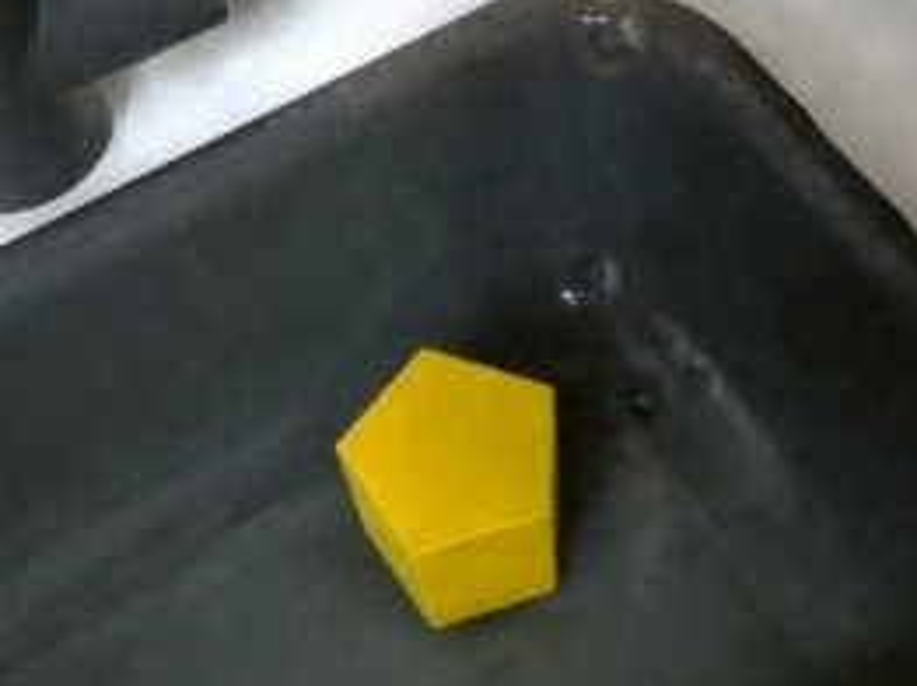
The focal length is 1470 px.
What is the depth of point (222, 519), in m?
0.293
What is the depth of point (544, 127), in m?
0.288
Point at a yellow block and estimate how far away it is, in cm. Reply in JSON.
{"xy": [425, 474], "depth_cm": 25.4}
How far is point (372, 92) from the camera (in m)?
0.263
